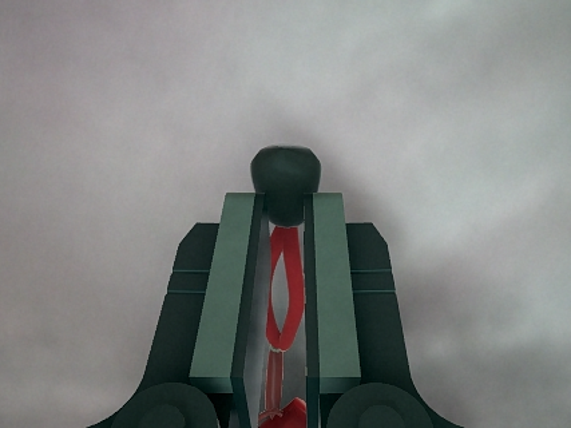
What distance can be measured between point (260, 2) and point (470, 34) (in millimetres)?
54

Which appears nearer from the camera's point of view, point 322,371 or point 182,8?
point 322,371

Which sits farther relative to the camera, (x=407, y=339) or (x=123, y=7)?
(x=407, y=339)

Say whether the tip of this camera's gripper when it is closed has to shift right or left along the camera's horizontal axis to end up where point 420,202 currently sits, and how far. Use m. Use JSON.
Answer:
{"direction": "right", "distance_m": 0.037}

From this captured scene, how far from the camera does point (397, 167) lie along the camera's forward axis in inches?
5.57

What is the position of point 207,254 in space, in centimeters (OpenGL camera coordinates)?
(-1.2, -0.7, -8.5)

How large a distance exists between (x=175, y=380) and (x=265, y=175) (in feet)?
0.121

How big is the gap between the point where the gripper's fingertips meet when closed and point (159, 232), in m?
0.064

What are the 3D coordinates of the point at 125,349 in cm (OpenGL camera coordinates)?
(-4.7, -4.0, -15.6)

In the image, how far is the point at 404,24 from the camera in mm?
133

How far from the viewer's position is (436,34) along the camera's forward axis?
0.133 metres

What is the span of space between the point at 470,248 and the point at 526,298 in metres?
0.024

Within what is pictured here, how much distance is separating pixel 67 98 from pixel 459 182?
0.107 meters

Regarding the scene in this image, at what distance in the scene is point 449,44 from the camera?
0.134 metres

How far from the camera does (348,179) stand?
14.3 cm

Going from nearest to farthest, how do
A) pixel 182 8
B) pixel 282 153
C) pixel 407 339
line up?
pixel 282 153
pixel 182 8
pixel 407 339

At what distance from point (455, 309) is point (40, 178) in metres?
0.122

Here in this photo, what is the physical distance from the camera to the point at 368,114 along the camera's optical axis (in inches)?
5.44

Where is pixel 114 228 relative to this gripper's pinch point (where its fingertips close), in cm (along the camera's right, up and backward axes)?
(-4.7, 0.4, -5.3)

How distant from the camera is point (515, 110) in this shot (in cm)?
13.7

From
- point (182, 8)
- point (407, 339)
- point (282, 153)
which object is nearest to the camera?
point (282, 153)

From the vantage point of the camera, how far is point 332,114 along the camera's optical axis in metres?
0.138

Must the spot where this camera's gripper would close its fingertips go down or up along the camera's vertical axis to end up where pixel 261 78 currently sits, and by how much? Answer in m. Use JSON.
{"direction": "up", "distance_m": 0.043}

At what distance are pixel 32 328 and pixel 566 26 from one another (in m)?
0.168

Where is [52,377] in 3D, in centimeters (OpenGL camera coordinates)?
(-6.9, -4.9, -15.8)

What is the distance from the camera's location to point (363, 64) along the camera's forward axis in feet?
0.443
